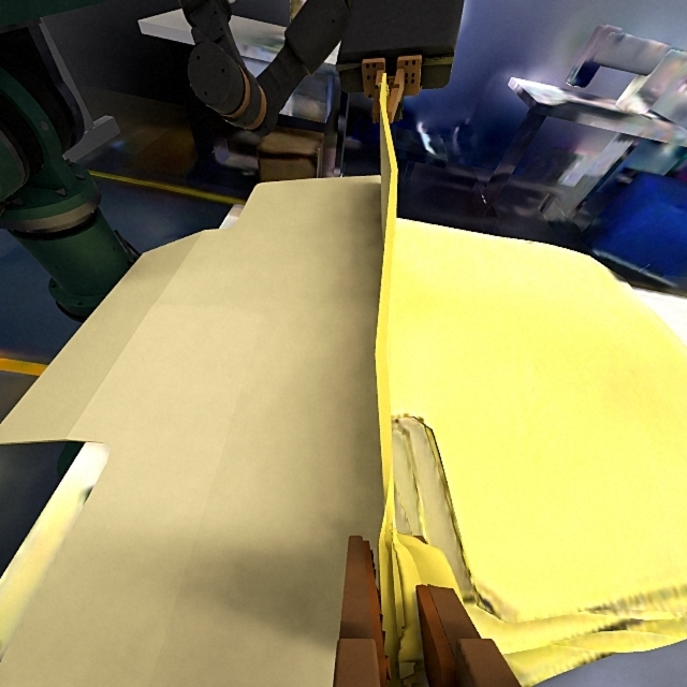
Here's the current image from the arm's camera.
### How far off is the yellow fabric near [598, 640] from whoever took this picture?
About 19.0 cm from the camera.

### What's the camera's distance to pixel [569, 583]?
Around 19.5 cm.

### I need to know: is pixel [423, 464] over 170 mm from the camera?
yes

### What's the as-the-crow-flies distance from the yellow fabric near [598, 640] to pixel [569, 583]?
They're about 4.0 cm apart.

